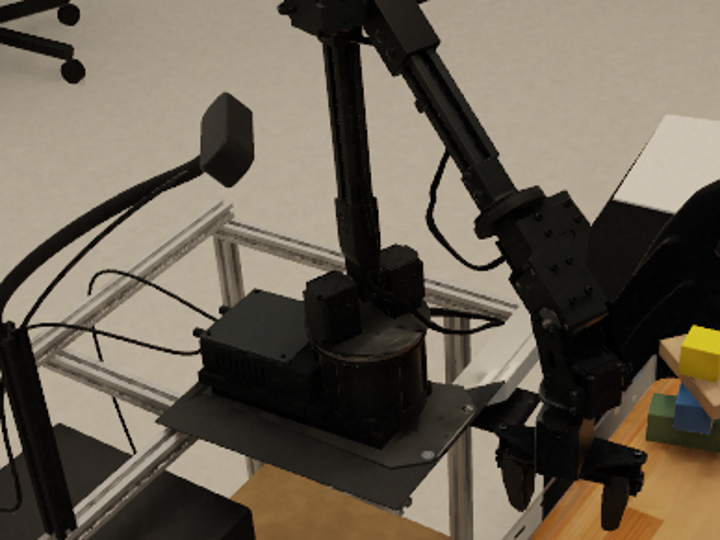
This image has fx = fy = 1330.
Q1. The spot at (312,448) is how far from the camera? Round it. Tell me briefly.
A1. 112 centimeters, roughly.

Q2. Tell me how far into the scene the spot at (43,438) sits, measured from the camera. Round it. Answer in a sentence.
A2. It's roughly 101 centimeters from the lens.

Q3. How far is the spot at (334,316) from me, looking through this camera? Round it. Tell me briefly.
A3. About 106 centimeters from the camera.

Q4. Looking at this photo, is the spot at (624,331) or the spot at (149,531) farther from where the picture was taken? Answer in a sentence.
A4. I think the spot at (624,331).

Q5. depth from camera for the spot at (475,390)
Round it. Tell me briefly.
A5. Roughly 117 centimeters.

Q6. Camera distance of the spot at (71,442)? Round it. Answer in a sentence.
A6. It's roughly 129 centimeters from the lens.

